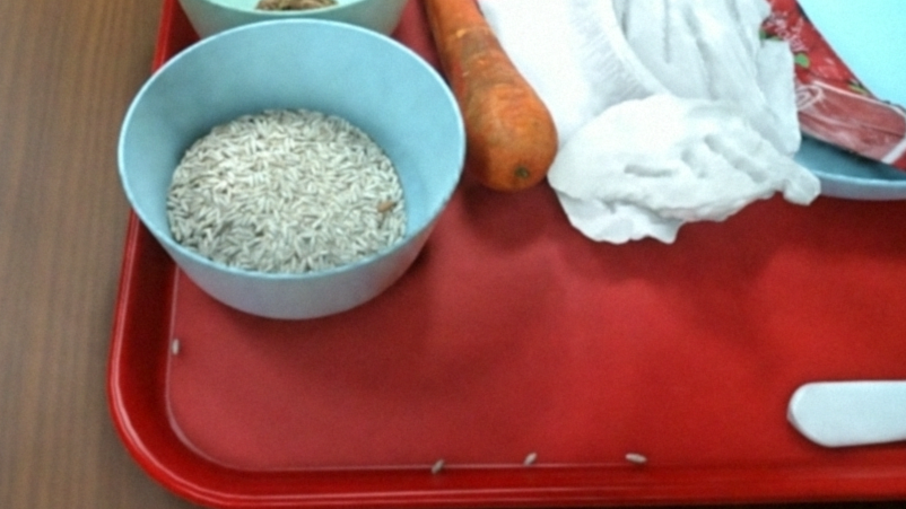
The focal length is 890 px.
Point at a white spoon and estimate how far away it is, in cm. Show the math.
Pixel: (855, 412)
Edge pixels: (848, 382), (850, 444)
Apparent size = √((850 − 848)² + (444 − 382)²) = 62 px
Real size ≈ 2.1 cm
Depth = focal length × real size / apparent size = 890 × 2.1 / 62 = 30.1 cm
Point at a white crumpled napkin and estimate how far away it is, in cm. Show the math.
Pixel: (700, 151)
Edge pixels: (558, 153), (796, 163)
Apparent size = √((796 − 558)² + (163 − 153)²) = 238 px
Real size ≈ 8.0 cm
Depth = focal length × real size / apparent size = 890 × 8.0 / 238 = 29.9 cm
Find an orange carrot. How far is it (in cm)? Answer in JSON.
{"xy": [511, 106], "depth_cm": 32.8}
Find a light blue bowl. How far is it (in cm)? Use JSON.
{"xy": [154, 123], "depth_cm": 32.7}
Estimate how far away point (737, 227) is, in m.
0.338
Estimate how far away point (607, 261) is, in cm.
32.9
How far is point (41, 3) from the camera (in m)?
0.433
